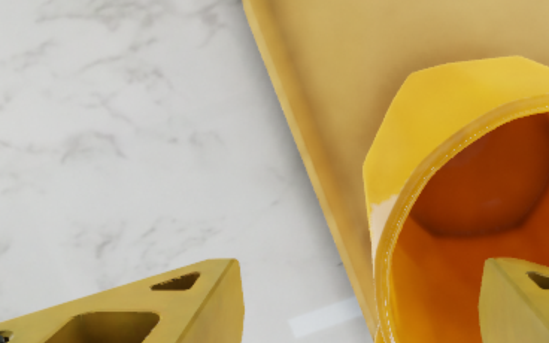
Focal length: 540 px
Need to know if the point at [440, 15] is further from the camera than the point at [6, 206]. no
camera to the point at [330, 209] distance pls
In centimeters, please. 20.4 centimetres
Distance of the point at [499, 294] from the lens? In centimeters, please. 8.0 centimetres
From where this photo was taken, how far away is the point at [82, 97]? In centimeters, please. 21.9 centimetres
Which is closer to where the photo was taken from, the point at [463, 173] or the point at [190, 224]? the point at [463, 173]
Give the 3D distance separating the point at [463, 173] and the point at [440, 15]. In centimeters, please. 6.0 centimetres
What's the length of the vector from the point at [190, 224] to the point at [6, 206]? In centimeters, please. 7.4 centimetres
Can you measure the point at [82, 97] to the point at [330, 209]? In centimeters, please. 10.5 centimetres
